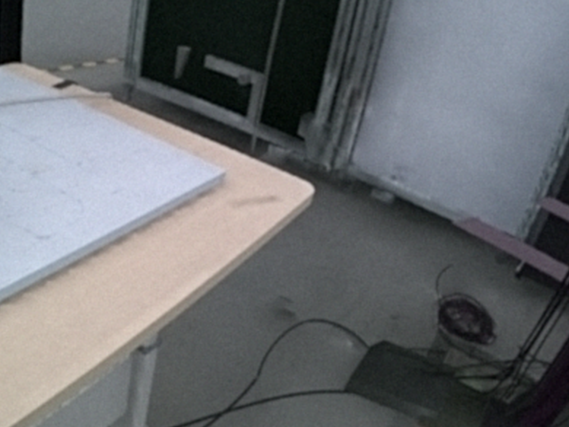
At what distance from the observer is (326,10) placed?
194.2 cm

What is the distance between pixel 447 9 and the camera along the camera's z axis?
5.721 ft

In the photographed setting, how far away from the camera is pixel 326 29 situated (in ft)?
6.47

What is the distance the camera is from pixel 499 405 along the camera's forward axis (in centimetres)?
125.6

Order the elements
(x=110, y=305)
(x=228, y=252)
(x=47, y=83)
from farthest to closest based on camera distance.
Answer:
(x=47, y=83)
(x=228, y=252)
(x=110, y=305)

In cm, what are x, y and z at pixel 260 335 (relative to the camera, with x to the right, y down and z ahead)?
(-5.5, 31.3, 134.2)

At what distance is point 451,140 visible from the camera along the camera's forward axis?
191.9 cm

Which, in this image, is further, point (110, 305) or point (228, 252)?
point (228, 252)

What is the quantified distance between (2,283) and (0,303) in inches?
0.74

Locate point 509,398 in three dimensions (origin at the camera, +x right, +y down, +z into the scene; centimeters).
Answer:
(60.9, 48.6, 127.9)

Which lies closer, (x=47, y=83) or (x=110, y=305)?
(x=110, y=305)

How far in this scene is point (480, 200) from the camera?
1948mm

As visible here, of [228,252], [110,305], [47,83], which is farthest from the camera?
[47,83]

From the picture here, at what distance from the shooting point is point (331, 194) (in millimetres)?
2125

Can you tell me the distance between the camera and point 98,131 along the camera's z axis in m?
0.63

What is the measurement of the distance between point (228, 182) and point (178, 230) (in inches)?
5.10

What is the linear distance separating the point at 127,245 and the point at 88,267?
51 millimetres

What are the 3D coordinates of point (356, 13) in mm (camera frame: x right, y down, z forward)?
(279, -706, 1820)

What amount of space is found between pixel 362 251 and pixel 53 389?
60.86 inches

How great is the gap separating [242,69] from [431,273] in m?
1.11

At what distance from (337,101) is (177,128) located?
1.33m

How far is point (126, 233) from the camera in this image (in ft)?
1.63
